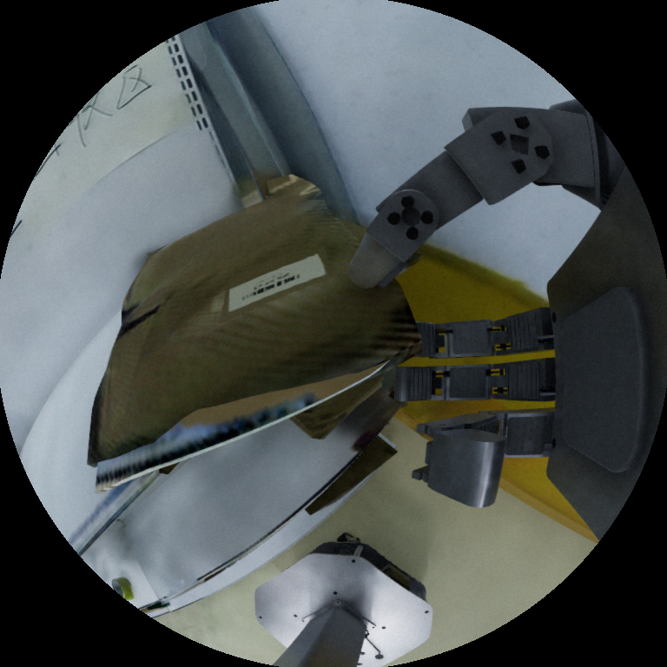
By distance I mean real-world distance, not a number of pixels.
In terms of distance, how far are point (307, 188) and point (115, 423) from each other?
0.977ft

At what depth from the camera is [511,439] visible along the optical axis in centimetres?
8.7

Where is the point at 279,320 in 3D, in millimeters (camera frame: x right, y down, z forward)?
(-25, -6, 105)

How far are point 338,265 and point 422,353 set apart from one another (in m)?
0.077

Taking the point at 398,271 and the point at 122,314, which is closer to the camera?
the point at 398,271

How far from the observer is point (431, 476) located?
7.0cm

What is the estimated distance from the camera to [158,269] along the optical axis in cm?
18.6

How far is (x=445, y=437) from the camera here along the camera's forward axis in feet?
0.225

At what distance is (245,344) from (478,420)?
11.2 centimetres

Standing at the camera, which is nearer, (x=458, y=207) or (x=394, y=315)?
(x=458, y=207)

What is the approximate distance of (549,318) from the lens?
0.305 ft

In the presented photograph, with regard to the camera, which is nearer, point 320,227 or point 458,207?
point 458,207

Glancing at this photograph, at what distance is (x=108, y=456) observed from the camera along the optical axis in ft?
0.249

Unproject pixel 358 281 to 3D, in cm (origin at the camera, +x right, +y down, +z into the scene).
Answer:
(1.0, -2.1, 9.4)

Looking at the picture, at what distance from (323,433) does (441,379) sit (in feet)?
1.054

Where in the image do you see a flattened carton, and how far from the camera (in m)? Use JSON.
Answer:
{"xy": [208, 425], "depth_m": 0.083}

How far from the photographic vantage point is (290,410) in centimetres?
8.2

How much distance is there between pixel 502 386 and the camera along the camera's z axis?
0.126 meters
